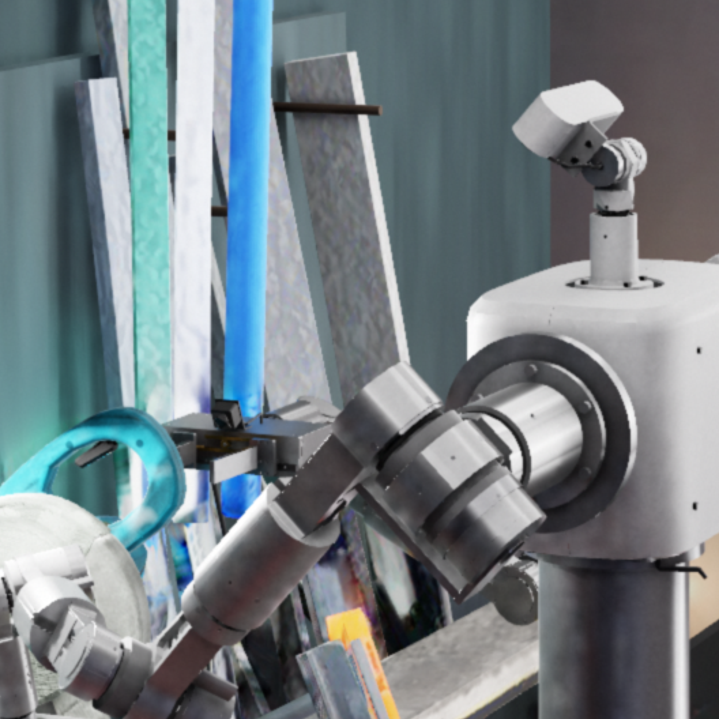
Input: I'd like the distance from the camera to the grey slab located at 356,270.
Output: 5.06 metres
Input: Report the depth value at the leaning dark profile located at 357,670.
Output: 4.14 metres
Input: Tell me the distance between the camera and the surface at 560,518.
Output: 3.16 metres
Input: how far is it the leaning dark profile located at 357,670 to the grey slab located at 356,270
Output: 1.03 metres
Input: How much is the distance from the surface at 236,568 to the surface at 358,192?
Output: 2.01 metres
Input: Give me the depth of the surface at 236,219.
Output: 4.08 metres
